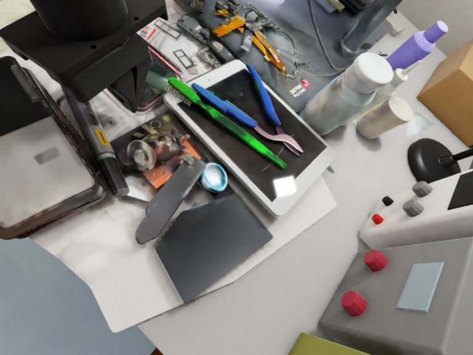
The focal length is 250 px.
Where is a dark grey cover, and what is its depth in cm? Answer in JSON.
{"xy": [215, 225], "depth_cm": 26.8}
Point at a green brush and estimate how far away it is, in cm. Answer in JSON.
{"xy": [210, 111], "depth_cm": 30.1}
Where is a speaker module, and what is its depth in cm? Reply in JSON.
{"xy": [199, 34], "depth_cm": 36.5}
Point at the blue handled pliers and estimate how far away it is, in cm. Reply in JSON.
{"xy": [228, 105], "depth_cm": 31.5}
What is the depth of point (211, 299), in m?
0.26
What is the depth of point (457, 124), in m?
0.49
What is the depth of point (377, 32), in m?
0.51
